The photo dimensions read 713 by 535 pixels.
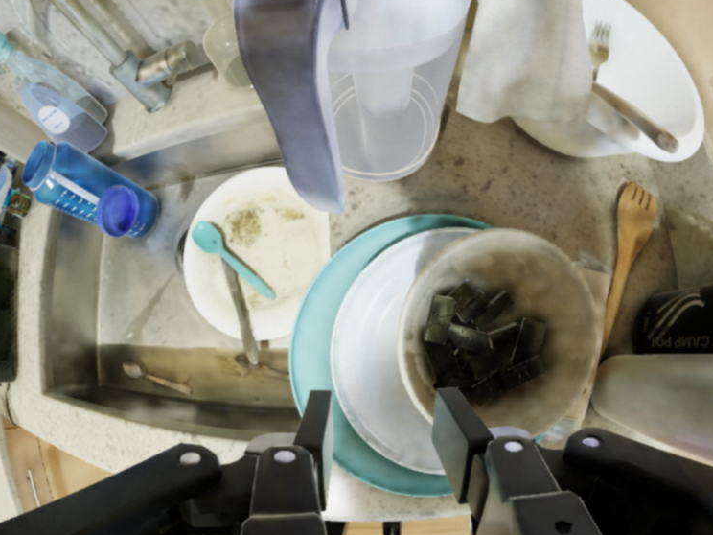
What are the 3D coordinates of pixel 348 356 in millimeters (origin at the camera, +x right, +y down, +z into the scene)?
(-7, 77, 273)

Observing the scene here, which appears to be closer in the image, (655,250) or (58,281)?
(655,250)

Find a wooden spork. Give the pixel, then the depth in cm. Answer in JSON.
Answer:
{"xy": [632, 237], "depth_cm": 27.8}

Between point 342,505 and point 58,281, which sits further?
point 58,281

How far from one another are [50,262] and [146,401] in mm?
305

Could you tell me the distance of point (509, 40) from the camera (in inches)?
5.15

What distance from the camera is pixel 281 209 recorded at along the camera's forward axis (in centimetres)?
49.2

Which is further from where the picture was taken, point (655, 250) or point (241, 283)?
point (241, 283)

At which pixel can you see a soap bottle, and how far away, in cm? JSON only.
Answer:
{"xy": [60, 120], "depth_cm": 30.9}

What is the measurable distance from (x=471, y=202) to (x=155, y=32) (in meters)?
0.475

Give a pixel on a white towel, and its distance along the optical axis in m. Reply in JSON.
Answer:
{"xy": [539, 75], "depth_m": 0.157}

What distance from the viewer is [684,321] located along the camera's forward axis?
0.184 metres

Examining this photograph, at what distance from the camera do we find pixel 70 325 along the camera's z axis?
1.420 feet

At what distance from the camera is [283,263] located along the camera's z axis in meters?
0.475

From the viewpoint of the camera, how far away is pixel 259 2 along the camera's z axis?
0.268ft

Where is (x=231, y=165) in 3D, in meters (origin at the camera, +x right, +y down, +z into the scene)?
(-0.220, -0.180, 0.522)

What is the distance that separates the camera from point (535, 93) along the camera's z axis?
0.170m

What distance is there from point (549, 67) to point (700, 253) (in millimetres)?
308

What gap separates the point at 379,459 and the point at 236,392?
0.938ft

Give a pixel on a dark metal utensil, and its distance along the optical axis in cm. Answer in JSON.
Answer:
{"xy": [250, 349], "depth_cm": 43.5}

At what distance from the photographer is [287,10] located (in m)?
0.083
